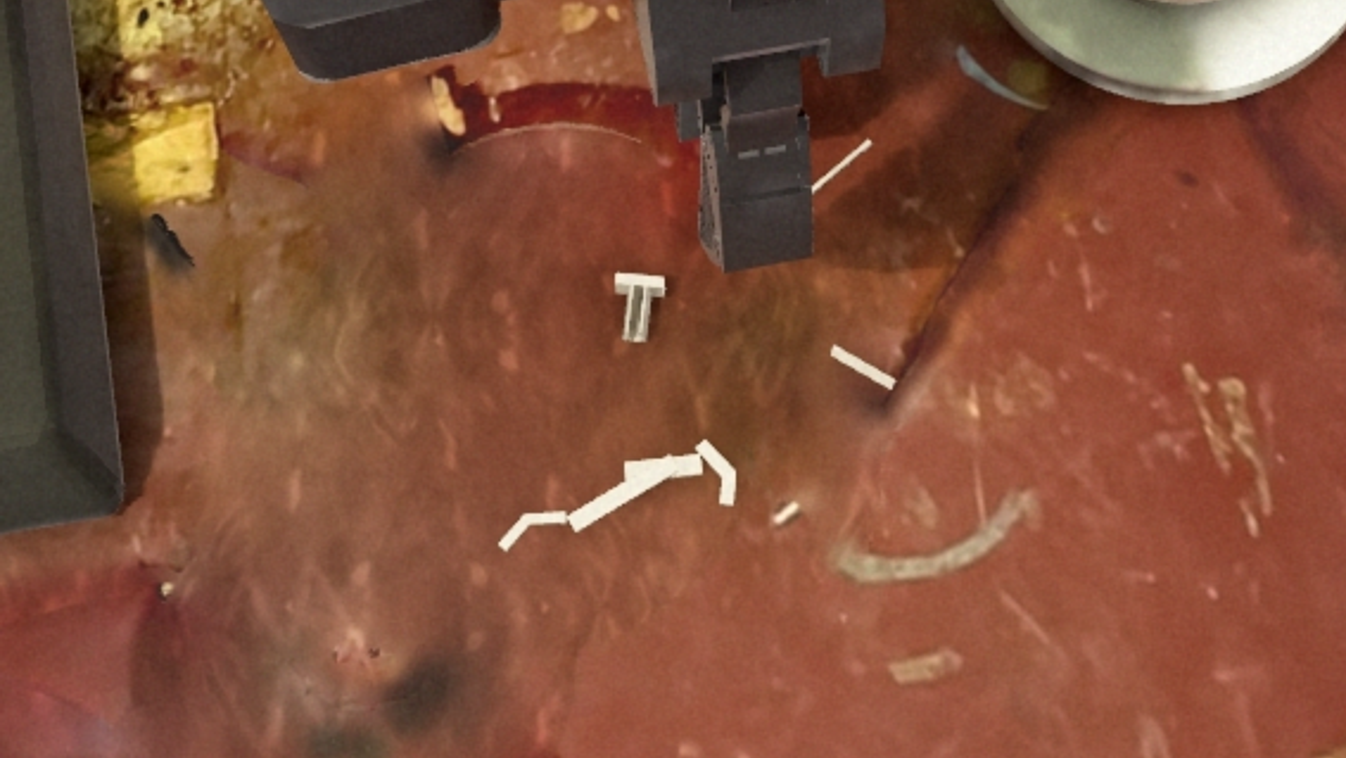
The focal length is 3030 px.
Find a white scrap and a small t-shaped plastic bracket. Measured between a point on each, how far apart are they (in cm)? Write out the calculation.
White scrap: at (616, 500), depth ≈ 88.6 cm
Small t-shaped plastic bracket: at (646, 283), depth ≈ 90.2 cm
Gap across the image ≈ 6.5 cm
Depth gap = 90.2 - 88.6 = 1.6 cm
Total distance = sqrt(gap across the image^2 + depth gap^2) = sqrt(6.5^2 + 1.6^2) = 6.7 cm
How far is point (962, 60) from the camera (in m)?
0.941
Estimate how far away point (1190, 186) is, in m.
0.931
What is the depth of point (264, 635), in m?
0.871
